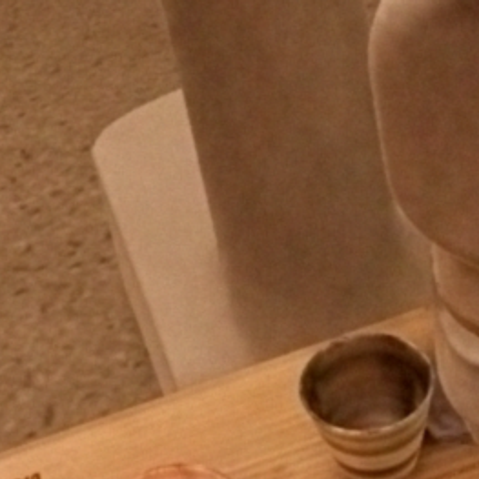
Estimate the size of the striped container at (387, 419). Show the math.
True size ≈ 9.0 cm
Edges: (346, 476), (378, 333)
Size in the image = √((378 − 346)² + (476 − 333)²) = 147 px
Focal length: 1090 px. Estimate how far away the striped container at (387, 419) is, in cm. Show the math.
Depth = focal length × true size / size in the image = 1090 × 9.0 / 147 = 66.7 cm
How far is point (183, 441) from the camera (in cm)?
73.6
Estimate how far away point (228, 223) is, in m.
0.981
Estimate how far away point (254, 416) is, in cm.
73.8
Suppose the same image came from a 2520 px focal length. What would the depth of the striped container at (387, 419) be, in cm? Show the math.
Depth = focal length × true size / size in the image = 2520 × 9.0 / 147 = 154.3 cm
